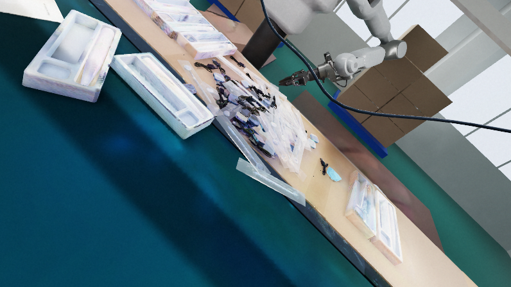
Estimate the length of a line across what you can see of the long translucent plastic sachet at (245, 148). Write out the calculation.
Actual span: about 18.2 cm
Opposite edges: (225, 123), (264, 172)
Span in the image = sqrt((264 - 225)^2 + (172 - 123)^2) = 63 px
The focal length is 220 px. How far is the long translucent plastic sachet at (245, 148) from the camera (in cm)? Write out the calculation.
Distance = focal length * actual span / span in the image = 220 * 18.2 / 63 = 63.6 cm
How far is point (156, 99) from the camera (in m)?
0.538
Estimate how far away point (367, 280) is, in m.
0.624
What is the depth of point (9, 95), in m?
0.383
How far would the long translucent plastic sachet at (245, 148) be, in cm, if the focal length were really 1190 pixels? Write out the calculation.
Distance = focal length * actual span / span in the image = 1190 * 18.2 / 63 = 343.8 cm
